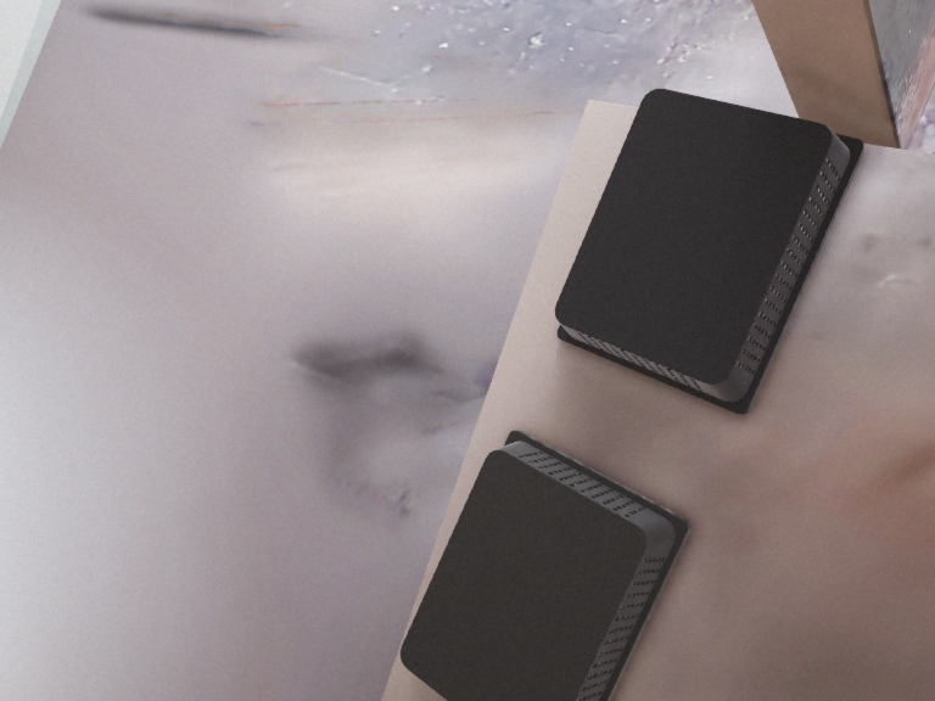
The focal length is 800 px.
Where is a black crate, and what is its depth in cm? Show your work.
Location: (503, 588)
Opposite edges: (445, 547), (638, 638)
Size in the image = √((638 − 445)² + (638 − 547)²) = 213 px
Real size ≈ 29.2 cm
Depth = focal length × real size / size in the image = 800 × 29.2 / 213 = 109.7 cm
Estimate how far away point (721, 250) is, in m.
1.01
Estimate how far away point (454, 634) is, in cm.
112.1
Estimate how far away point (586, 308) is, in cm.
109.2
